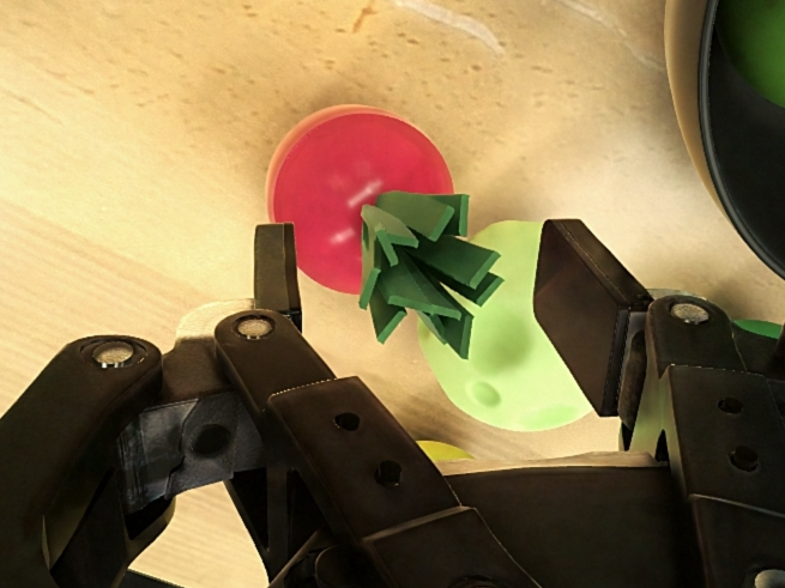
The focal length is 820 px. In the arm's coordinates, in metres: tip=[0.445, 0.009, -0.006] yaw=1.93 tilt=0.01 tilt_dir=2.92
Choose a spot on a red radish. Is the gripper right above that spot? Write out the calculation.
Red radish: pixel (334, 195)
Spot straight below the gripper: (390, 216)
Error right in the picture ≈ -0.011 m
Error up in the picture ≈ -0.001 m
Picture right, in the arm's axes = (cos(yaw), sin(yaw)) = (cos(1.93), sin(1.93)) = (-0.352, 0.936)
Picture up, in the arm's axes = (-sin(yaw), cos(yaw)) = (-0.936, -0.352)
Move = error right * picture right + error up * picture up = -0.011 * (-0.352, 0.936) + (-0.001) * (-0.936, -0.352) = (0.005, -0.010) m
Goal = tip + move = (0.445, 0.009) + (0.005, -0.010) = (0.450, -0.001) m
Length of the move = sqrt(0.005^2 + (-0.010)^2) = 0.011 m
Lined up (within 0.02 m)? 0.011 < 0.02, so yes
